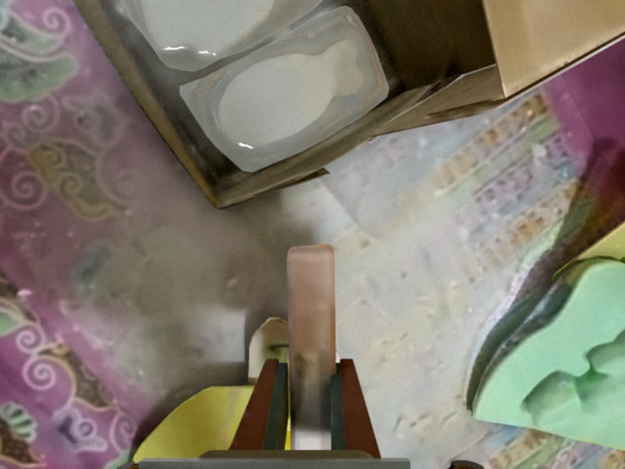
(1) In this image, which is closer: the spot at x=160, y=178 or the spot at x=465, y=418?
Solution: the spot at x=160, y=178
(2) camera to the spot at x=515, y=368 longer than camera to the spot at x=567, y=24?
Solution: yes
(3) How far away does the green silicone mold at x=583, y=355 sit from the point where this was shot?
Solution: approx. 27.8cm
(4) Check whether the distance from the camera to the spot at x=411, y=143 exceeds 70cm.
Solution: no
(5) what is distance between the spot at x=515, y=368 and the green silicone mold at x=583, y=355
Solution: approx. 3.4cm
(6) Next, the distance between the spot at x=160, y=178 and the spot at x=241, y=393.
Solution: approx. 10.1cm
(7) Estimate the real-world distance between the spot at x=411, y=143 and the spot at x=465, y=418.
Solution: approx. 14.4cm
